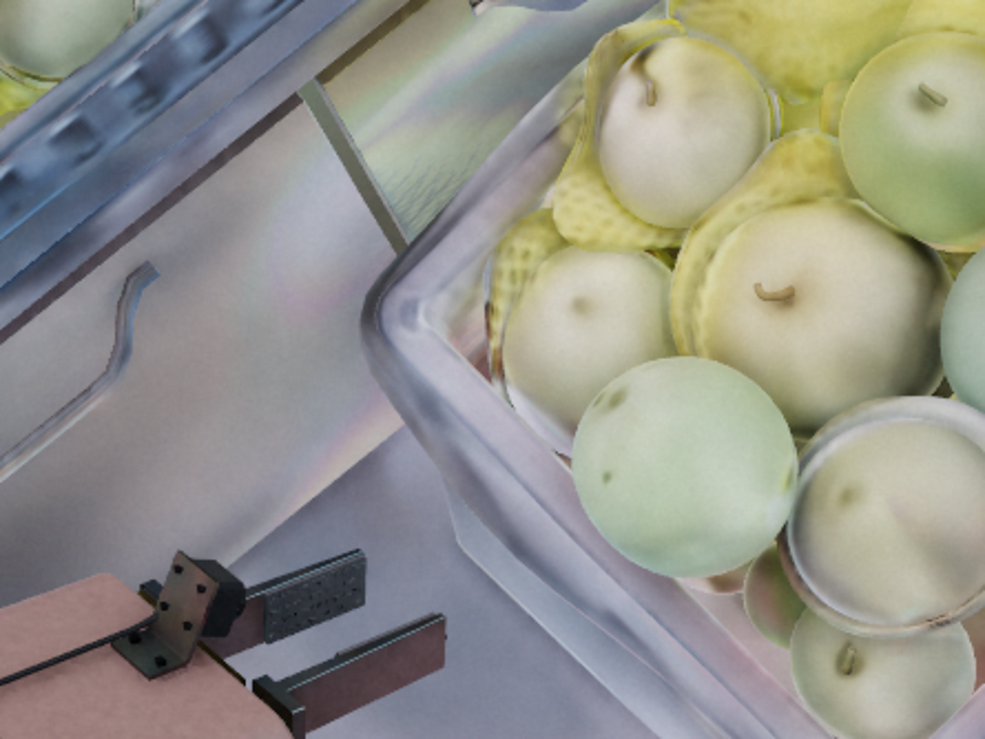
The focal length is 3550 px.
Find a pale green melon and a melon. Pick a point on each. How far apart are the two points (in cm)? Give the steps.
Pale green melon: at (678, 494), depth ≈ 152.6 cm
Melon: at (919, 507), depth ≈ 154.1 cm
Difference across the image ≈ 10.5 cm
Depth difference = 154.1 - 152.6 = 1.5 cm
Distance = sqrt(difference across the image^2 + depth difference^2) = sqrt(10.5^2 + 1.5^2) = 10.6 cm
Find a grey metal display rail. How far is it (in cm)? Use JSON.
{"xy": [213, 12], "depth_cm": 151.5}
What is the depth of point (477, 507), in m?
1.647
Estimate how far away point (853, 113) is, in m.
1.587
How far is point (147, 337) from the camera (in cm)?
177.1
